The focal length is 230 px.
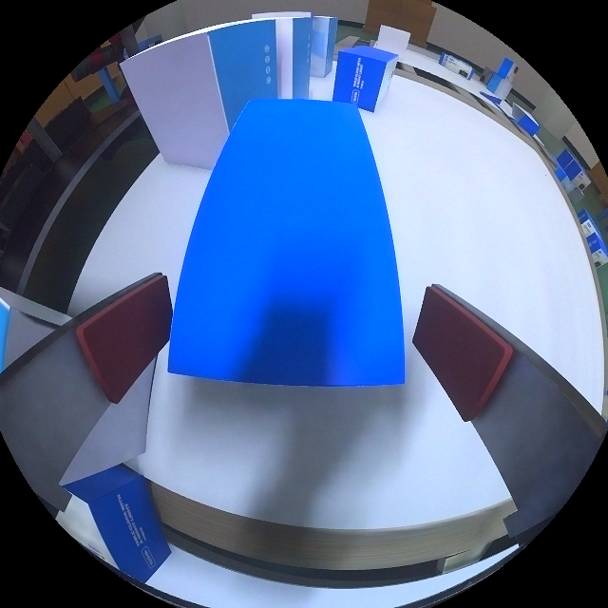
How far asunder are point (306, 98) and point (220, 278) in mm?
337

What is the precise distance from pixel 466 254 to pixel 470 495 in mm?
242

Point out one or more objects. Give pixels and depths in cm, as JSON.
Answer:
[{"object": "box", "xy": [362, 75], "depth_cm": 20.4}]

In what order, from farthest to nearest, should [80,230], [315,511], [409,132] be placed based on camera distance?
[80,230] > [409,132] > [315,511]

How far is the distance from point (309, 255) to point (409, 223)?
16.9 centimetres

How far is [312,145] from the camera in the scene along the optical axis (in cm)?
8.7

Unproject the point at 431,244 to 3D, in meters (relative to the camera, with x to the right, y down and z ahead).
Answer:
(0.121, -0.056, 0.186)

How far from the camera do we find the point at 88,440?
0.228 feet

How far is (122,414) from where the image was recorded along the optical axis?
10.3 centimetres

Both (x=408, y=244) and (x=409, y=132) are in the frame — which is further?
(x=409, y=132)

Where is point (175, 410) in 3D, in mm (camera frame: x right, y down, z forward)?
(-96, 80, 138)

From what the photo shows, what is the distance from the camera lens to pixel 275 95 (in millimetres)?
165

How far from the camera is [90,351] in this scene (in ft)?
0.115

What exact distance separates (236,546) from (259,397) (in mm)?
151

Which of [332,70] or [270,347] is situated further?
[332,70]

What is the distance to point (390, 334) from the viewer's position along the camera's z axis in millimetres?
63

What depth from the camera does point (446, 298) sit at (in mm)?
60

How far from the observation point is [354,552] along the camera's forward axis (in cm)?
10.8
